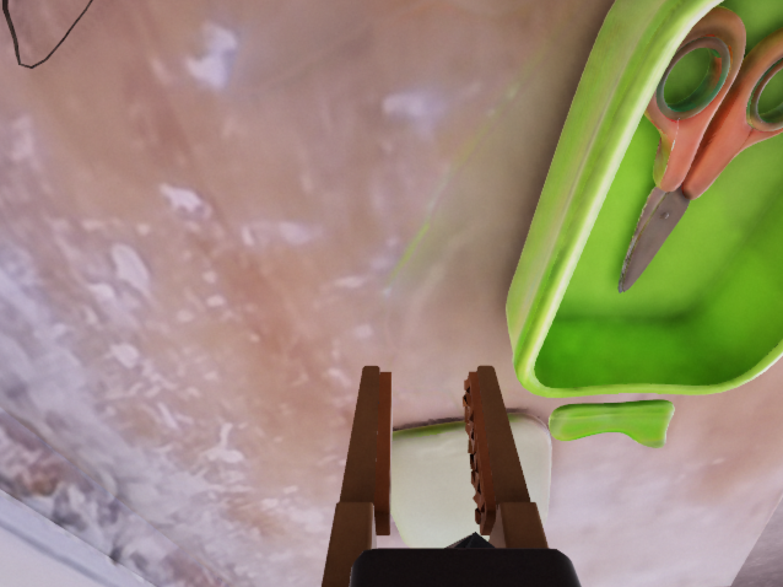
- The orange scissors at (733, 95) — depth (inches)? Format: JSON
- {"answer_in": 6.7}
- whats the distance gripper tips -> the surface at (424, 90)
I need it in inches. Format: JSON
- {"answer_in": 4.1}
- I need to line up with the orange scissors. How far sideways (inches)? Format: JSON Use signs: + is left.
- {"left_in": -4.2}
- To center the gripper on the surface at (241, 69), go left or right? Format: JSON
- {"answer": "left"}
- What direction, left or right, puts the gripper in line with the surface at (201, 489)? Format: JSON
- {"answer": "left"}
